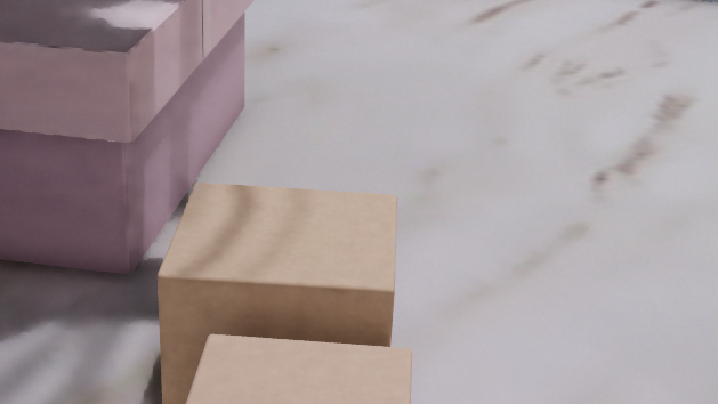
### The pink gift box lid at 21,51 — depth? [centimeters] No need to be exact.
31 cm

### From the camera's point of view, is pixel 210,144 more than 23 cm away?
Yes

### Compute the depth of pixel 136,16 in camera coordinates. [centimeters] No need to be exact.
34 cm

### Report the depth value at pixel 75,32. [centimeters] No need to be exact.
32 cm

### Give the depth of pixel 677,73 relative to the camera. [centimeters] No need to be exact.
54 cm

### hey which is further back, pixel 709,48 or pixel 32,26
Pixel 709,48

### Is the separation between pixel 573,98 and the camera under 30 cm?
No

